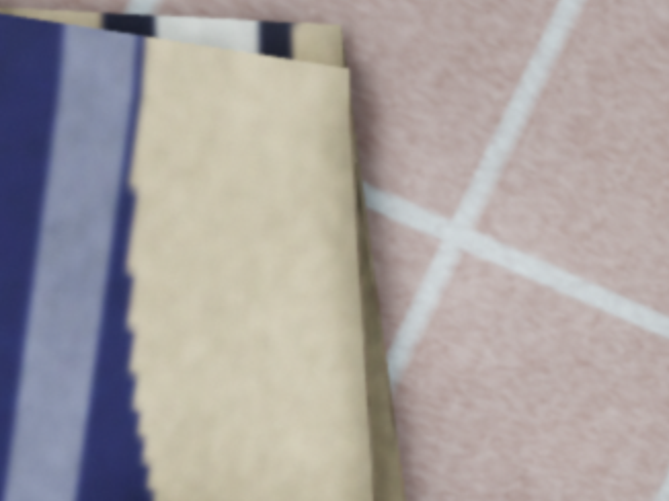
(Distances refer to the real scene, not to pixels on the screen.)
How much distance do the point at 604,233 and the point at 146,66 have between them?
6.5cm

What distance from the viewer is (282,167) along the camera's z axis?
0.469ft

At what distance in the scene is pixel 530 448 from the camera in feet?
0.575

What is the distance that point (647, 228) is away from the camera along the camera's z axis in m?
0.172

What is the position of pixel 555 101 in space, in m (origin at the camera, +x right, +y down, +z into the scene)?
(0.027, -0.018, 0.163)

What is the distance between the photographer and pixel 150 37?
137 millimetres

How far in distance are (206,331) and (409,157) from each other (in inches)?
1.33

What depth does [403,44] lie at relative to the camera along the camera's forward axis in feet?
0.505

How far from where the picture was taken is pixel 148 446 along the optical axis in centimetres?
14.3

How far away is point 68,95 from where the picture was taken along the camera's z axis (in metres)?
0.133

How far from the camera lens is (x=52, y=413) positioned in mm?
139

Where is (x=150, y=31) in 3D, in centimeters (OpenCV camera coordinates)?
(-2.0, -2.3, 14.0)

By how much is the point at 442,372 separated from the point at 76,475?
0.050m

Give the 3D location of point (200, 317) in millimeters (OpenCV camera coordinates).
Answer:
(-15, 7, 143)

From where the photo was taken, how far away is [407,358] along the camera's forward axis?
165 mm

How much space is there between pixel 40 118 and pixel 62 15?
0.012 metres
